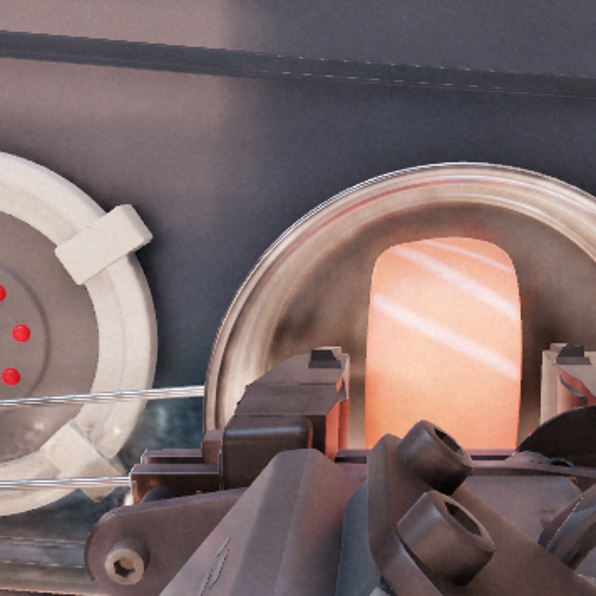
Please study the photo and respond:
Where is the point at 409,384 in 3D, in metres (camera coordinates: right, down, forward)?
(0.021, 0.016, 0.170)

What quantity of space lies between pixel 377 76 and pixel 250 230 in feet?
0.142

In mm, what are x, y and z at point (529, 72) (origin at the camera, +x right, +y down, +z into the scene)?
(49, -47, 193)

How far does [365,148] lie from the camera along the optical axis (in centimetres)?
20.3

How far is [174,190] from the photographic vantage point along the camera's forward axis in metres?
0.208

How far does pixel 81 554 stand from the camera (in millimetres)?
221

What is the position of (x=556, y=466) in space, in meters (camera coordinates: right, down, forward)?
(0.034, 0.022, 0.121)

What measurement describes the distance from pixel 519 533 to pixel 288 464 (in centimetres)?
1.7

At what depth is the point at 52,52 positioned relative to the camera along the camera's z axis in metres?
0.206

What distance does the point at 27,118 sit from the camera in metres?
0.209

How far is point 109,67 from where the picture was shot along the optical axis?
206 millimetres

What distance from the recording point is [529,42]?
7.55 inches

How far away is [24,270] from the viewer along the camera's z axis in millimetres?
210

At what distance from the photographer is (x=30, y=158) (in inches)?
8.29
